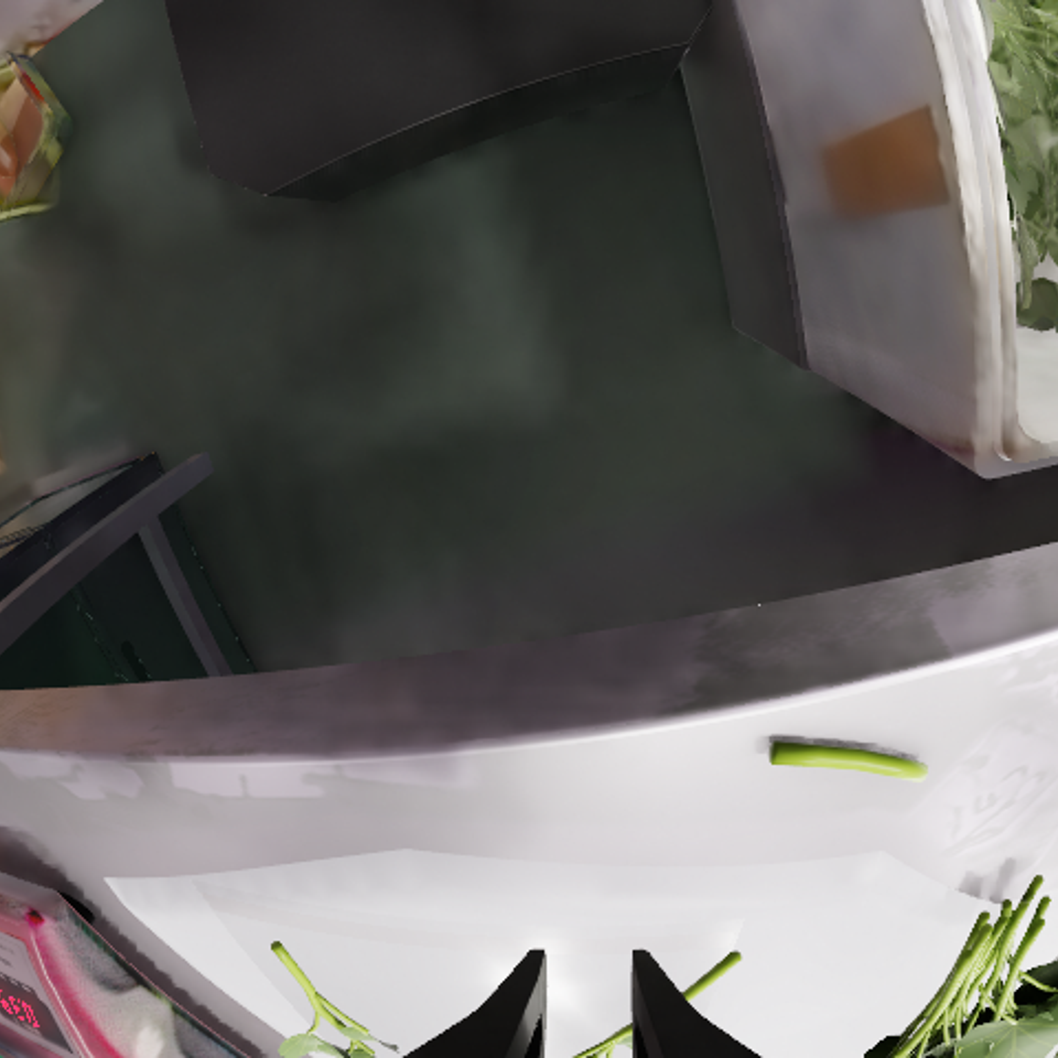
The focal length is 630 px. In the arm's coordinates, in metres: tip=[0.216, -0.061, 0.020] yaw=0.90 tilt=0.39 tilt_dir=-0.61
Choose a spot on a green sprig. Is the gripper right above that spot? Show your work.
Green sprig: pixel (360, 1032)
Going straight down, the gripper lands at: (586, 801)
Offset right in the picture ≈ -0.103 m
Offset up in the picture ≈ -0.162 m
Picture right, in the arm's axes = (cos(yaw), sin(yaw)) = (cos(0.90), sin(0.90)) = (0.622, 0.783)
Picture up, in the arm's axes = (-sin(yaw), cos(yaw)) = (-0.783, 0.622)
Move = offset right × picture right + offset up × picture up = -0.103 × (0.622, 0.783) + (-0.162) × (-0.783, 0.622) = (0.063, -0.181) m
Goal = tip + move = (0.216, -0.061) + (0.063, -0.181) = (0.279, -0.242) m
Distance to move = √(0.063² + (-0.181)²) = 0.192 m
Lined up (within 0.02 m)? 0.192 ≥ 0.02, so no
